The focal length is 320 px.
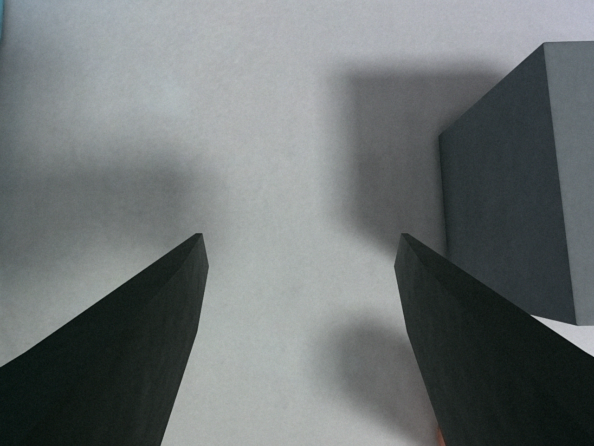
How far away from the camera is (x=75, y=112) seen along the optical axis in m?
0.19

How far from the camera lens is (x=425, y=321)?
0.06m

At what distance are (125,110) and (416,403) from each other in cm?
22.6

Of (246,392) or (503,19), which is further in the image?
(503,19)

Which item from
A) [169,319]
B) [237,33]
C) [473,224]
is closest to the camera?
[169,319]

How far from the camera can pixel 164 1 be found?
0.640 ft

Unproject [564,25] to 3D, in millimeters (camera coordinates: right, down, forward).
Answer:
(158, -117, 192)

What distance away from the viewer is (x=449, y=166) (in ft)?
0.56

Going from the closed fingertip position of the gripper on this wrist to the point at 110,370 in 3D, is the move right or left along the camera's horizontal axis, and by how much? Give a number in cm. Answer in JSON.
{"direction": "left", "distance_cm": 2.6}

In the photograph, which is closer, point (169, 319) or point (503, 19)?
point (169, 319)

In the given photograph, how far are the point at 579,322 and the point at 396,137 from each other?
4.79 inches

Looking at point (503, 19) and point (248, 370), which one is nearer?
point (248, 370)

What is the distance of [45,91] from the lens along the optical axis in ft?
0.62

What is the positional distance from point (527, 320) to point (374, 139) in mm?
152

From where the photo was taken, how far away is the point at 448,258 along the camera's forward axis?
0.575 ft

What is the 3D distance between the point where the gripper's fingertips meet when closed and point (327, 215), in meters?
0.10

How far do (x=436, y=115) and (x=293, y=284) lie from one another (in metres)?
0.13

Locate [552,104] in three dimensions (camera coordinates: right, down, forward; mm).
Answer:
(81, -38, 103)

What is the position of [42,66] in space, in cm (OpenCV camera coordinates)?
(-14.9, -9.2, 19.1)

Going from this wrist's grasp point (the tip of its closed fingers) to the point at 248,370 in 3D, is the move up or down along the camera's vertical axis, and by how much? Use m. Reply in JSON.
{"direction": "down", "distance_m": 0.069}

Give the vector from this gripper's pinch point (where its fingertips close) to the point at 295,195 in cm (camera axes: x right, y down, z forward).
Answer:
(-0.2, -2.3, 10.3)

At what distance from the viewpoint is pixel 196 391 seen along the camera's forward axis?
0.556 ft

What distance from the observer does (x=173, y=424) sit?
16.8 centimetres

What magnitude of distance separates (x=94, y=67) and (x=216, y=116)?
7.8cm

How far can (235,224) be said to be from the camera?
0.18 metres

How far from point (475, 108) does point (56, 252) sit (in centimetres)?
22.5

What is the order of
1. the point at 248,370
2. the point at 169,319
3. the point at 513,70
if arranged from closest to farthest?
the point at 169,319, the point at 513,70, the point at 248,370
